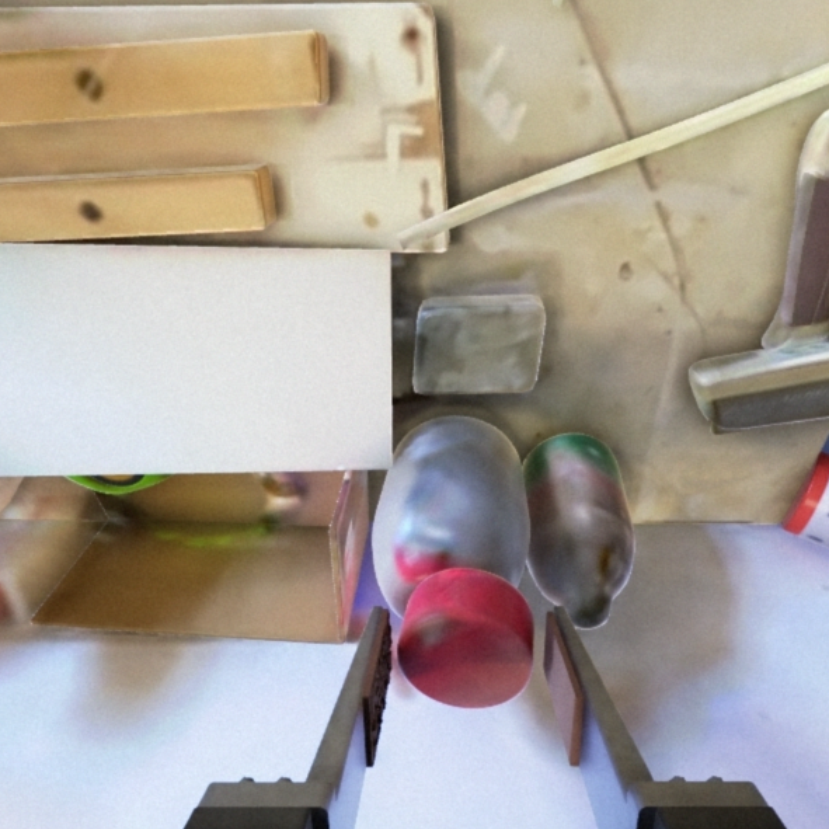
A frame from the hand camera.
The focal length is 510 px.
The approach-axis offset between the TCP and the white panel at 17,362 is 2.1 inches.
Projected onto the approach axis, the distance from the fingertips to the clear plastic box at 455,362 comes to 3.3 inches.
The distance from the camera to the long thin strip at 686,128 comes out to 7.8 inches.
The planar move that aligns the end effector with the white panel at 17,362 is 7.3 inches left and 3.8 inches up.
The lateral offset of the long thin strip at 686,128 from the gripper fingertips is 3.3 inches right.
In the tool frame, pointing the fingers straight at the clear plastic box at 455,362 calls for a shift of 0.2 inches left and 3.7 inches up.
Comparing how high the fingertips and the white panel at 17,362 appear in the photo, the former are lower.
